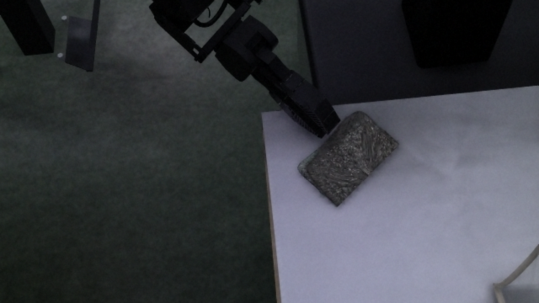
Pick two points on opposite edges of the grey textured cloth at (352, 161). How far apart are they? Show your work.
Physical span ≈ 7.9 cm
Edges: (328, 137), (367, 175)
Apparent span = √((367 − 328)² + (175 − 137)²) = 54 px
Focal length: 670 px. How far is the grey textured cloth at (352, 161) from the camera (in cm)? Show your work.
Depth = focal length × physical span / apparent span = 670 × 7.9 / 54 = 98.0 cm
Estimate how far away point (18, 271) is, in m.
1.538
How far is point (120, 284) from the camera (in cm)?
151.3
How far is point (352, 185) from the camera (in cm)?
91.1
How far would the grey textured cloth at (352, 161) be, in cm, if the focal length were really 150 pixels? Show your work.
Depth = focal length × physical span / apparent span = 150 × 7.9 / 54 = 21.9 cm
